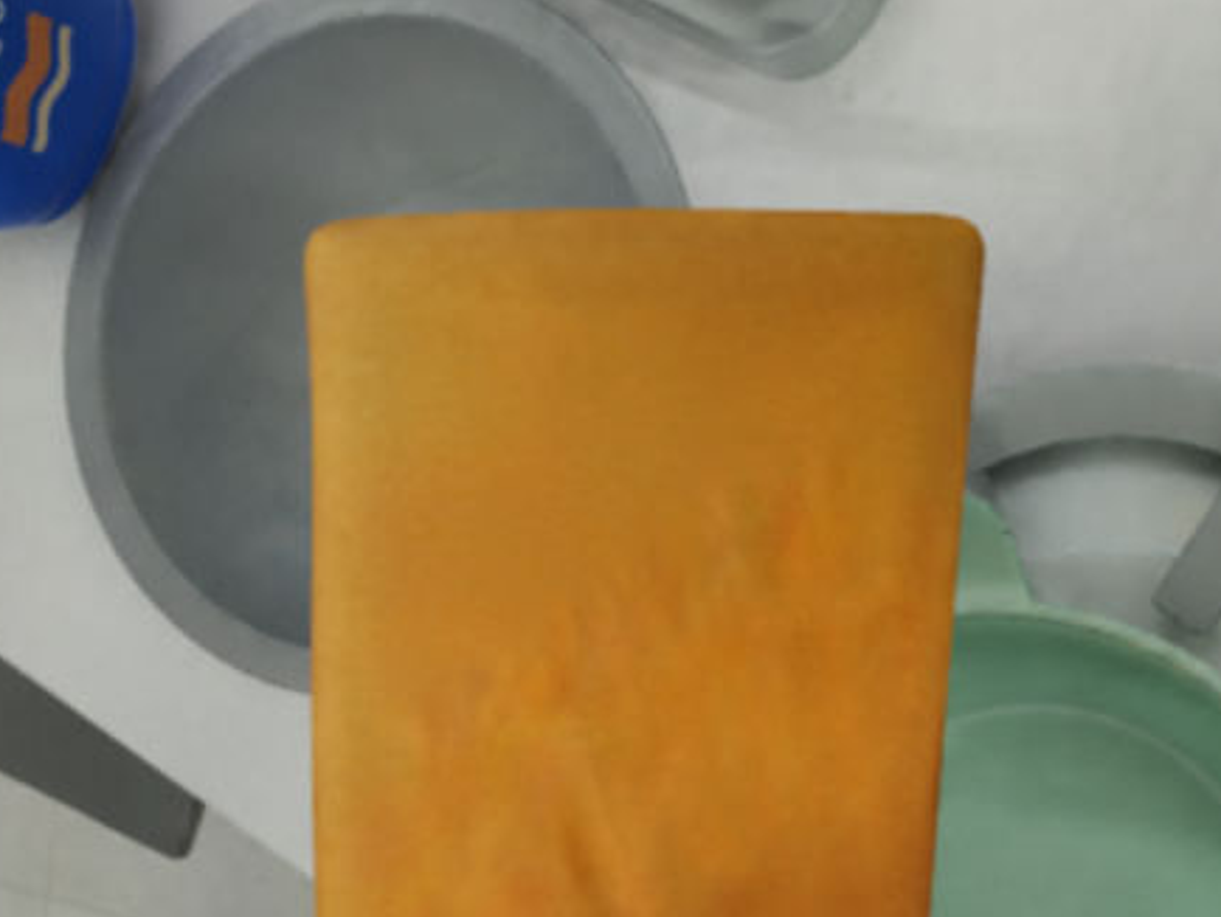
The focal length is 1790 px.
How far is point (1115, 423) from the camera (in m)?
0.327
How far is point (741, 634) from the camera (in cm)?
14.6
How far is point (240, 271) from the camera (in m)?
0.455
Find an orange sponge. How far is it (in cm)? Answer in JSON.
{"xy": [566, 912], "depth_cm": 13.9}
